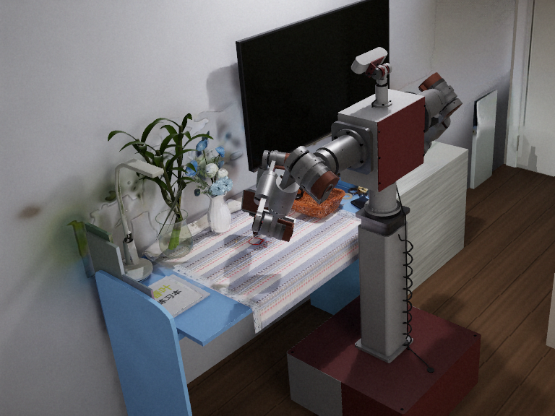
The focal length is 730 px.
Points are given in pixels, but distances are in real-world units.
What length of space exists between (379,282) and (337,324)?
0.451m

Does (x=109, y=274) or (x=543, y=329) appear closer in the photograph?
(x=109, y=274)

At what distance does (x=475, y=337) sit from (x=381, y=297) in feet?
1.639

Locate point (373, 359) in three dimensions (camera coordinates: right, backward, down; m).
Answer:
(0.388, -2.929, 0.609)

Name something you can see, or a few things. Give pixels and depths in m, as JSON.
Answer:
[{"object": "grey book", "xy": [100, 253], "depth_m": 2.625}, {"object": "white desk lamp", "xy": [142, 271], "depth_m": 2.745}, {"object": "white vase", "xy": [218, 225], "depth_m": 2.967}, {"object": "exercise book", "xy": [183, 281], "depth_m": 2.689}, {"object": "glass vase", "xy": [179, 240], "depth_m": 2.801}, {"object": "green book", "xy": [100, 231], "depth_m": 2.593}]

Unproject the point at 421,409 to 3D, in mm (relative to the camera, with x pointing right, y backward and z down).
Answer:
(546, -2757, 765)

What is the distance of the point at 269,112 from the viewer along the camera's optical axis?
10.100 ft

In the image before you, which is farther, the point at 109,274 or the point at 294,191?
the point at 109,274

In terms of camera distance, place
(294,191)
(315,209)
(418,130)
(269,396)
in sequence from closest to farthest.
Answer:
(294,191) < (418,130) < (315,209) < (269,396)

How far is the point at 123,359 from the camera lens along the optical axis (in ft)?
9.234

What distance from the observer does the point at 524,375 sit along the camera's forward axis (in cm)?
322.1

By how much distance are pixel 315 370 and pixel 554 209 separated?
7.520ft

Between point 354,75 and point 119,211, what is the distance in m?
1.344

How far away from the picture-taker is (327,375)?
287.0 centimetres

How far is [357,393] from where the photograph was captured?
278.4cm

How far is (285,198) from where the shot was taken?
243.0 cm

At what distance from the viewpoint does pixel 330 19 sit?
3.183 metres

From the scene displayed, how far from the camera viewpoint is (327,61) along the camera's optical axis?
10.650ft
